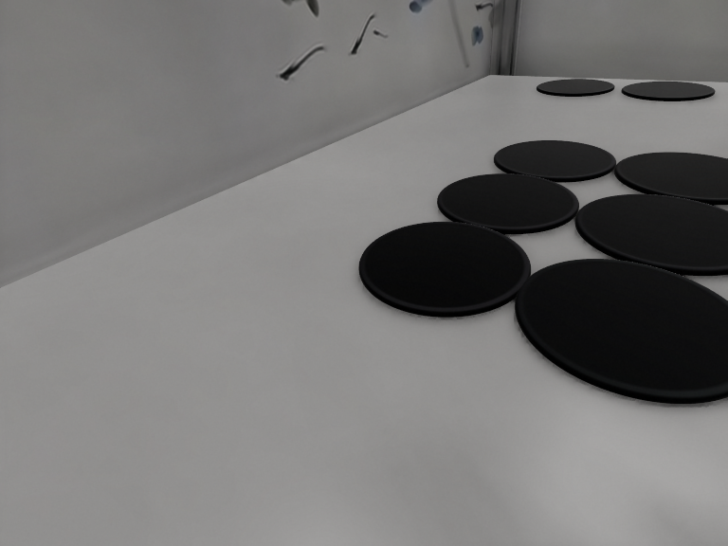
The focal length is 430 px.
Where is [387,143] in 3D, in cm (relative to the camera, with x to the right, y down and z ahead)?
(2.9, -16.0, 52.6)

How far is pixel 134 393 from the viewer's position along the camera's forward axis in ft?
0.708

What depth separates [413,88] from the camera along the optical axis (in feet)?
2.223

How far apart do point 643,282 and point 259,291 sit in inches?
9.22

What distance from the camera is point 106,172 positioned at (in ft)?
1.200

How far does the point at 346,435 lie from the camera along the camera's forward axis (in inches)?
7.29

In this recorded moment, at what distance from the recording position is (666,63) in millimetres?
715

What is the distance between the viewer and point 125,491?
172 mm

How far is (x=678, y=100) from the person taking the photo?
569mm

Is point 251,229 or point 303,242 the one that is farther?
point 251,229

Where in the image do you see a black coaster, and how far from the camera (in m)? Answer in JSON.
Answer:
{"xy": [639, 228], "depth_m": 0.298}

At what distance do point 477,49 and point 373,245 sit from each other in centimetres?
65.6

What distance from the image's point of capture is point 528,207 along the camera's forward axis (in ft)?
1.118

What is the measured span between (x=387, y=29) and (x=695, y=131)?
0.398m

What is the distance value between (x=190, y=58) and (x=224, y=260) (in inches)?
8.27

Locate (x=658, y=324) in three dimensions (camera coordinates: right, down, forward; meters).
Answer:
(0.151, 0.026, 0.219)

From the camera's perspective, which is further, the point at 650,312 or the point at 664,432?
the point at 650,312
